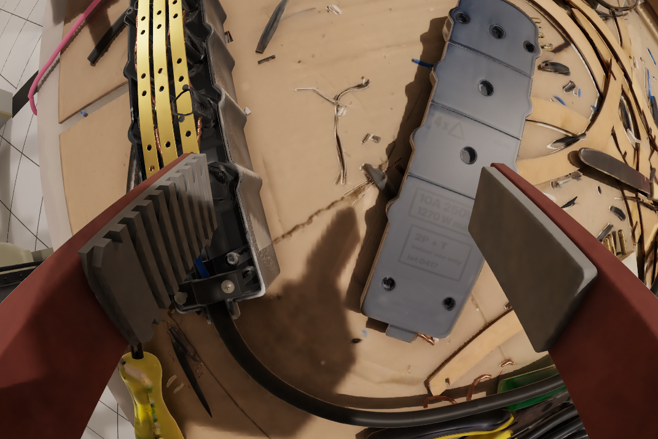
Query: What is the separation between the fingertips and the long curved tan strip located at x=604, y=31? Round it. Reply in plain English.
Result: The long curved tan strip located at x=604, y=31 is located 24 centimeters from the end effector's fingertips.
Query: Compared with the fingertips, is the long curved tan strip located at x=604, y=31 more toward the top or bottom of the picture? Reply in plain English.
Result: The long curved tan strip located at x=604, y=31 is closer to the top edge than the fingertips.
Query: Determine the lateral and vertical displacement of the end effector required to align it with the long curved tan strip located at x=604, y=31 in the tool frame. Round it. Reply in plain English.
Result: The in-plane displacement from the gripper axis to the long curved tan strip located at x=604, y=31 amounts to 19 centimeters to the right and 8 centimeters up.
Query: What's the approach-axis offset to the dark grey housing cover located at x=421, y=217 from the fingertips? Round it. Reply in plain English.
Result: Along the tool axis, the dark grey housing cover located at x=421, y=217 sits beyond the tool tip by 5 centimeters.
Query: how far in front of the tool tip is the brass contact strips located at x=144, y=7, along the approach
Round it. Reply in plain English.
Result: The approach depth from the fingertips to the brass contact strips located at x=144, y=7 is about 7 centimeters.
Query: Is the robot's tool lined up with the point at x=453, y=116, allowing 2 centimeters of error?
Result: No
